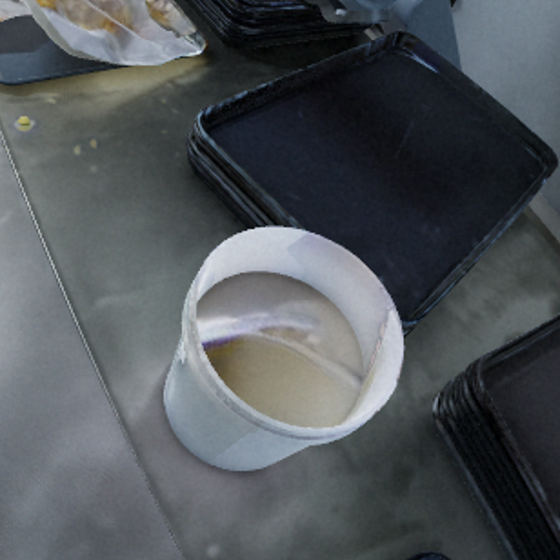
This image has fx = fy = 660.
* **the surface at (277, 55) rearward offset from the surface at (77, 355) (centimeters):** 45.4
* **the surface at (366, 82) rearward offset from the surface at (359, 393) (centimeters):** 44.9
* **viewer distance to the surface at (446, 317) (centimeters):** 91.4
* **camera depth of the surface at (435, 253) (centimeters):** 89.3
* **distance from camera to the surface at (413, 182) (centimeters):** 96.5
